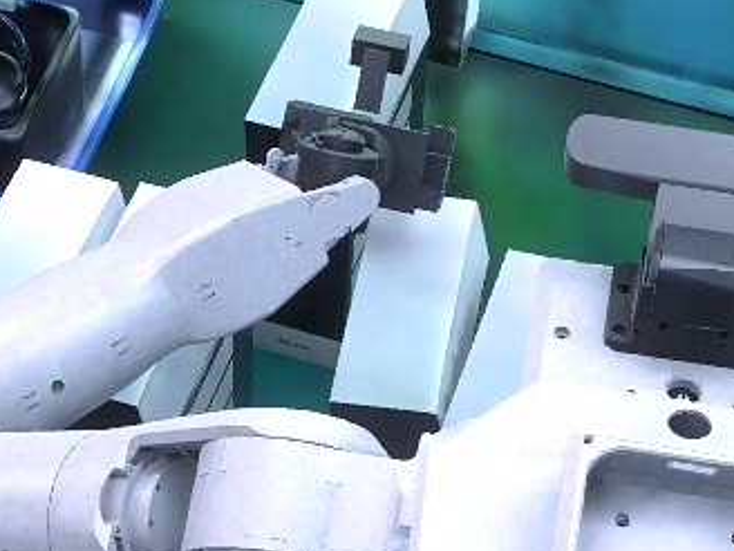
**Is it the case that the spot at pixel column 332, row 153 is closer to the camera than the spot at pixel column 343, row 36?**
yes

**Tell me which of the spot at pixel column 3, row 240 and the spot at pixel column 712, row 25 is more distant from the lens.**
spot at pixel column 712, row 25

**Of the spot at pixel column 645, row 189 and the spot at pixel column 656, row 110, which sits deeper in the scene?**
spot at pixel column 656, row 110

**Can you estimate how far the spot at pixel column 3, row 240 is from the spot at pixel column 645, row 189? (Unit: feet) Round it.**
3

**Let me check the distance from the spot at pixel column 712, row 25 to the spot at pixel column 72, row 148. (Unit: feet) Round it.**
2

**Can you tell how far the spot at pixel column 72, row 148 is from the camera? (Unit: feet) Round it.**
9

